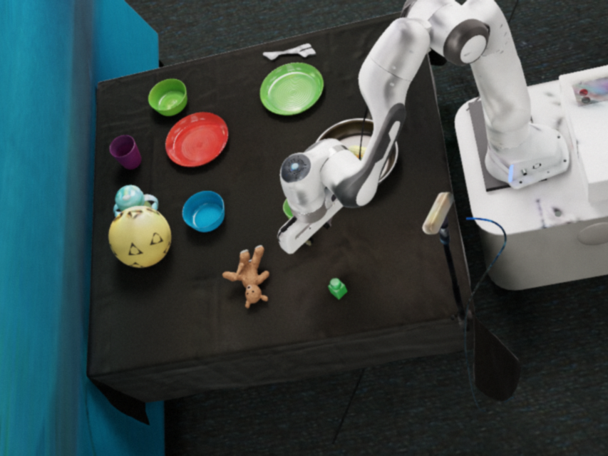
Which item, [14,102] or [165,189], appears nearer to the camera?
[14,102]

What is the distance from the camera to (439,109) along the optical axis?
128.34 inches

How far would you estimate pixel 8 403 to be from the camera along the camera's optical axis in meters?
1.863

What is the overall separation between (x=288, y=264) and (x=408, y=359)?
0.610 m

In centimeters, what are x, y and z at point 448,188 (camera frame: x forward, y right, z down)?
(243.7, 37.5, -10.3)

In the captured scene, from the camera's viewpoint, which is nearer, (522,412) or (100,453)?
(100,453)

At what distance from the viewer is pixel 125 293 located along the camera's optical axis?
8.206 ft

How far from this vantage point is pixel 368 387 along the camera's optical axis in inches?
110.60

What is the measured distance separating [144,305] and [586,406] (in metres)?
1.259

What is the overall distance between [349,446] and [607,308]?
2.821ft

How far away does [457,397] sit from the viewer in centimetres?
273.3

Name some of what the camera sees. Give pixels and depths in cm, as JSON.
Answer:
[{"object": "red plate", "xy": [197, 133], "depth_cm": 271.5}, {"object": "green plate", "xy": [291, 90], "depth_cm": 271.5}, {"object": "green bowl", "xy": [163, 101], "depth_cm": 280.7}, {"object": "blue bowl", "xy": [208, 208], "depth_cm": 257.4}, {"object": "grey cutlery", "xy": [269, 54], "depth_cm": 279.7}, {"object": "yellow ball", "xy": [137, 241], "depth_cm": 241.4}]

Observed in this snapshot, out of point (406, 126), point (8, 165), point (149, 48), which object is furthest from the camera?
point (149, 48)

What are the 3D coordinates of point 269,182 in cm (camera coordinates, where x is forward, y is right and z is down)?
(257.4, -9.6, -12.4)

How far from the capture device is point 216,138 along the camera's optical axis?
105.91 inches

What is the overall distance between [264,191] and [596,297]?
41.24 inches

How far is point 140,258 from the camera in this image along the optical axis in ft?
8.006

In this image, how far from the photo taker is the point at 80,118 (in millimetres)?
2669
